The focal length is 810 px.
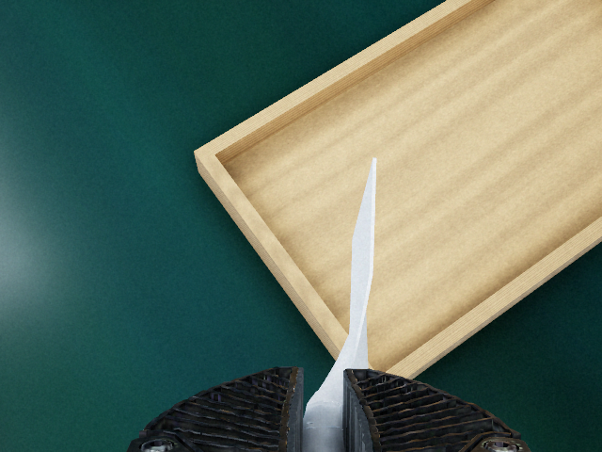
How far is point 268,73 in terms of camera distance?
47.6 cm

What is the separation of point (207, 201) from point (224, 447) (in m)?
0.321

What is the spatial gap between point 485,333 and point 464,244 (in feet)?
0.158

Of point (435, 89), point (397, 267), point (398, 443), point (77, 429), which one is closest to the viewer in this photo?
point (398, 443)

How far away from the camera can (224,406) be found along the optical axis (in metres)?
0.148

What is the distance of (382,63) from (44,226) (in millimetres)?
209

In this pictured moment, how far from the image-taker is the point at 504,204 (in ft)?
1.430

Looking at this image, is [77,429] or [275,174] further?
[275,174]

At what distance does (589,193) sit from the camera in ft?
1.441

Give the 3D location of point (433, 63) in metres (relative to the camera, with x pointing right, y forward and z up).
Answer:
(0.077, 0.470, 0.095)

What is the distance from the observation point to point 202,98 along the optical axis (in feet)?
1.538

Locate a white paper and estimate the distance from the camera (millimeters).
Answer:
[324, 437], 168 millimeters

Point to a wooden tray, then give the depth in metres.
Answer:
(443, 18), 0.464 metres

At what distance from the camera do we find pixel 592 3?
19.22 inches

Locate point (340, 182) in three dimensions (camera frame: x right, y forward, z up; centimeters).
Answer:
(2.1, 44.0, 2.4)

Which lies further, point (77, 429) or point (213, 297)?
point (213, 297)

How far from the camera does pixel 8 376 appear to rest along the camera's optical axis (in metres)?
0.405

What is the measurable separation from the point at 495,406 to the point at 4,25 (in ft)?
1.172

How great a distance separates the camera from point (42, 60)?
0.477m
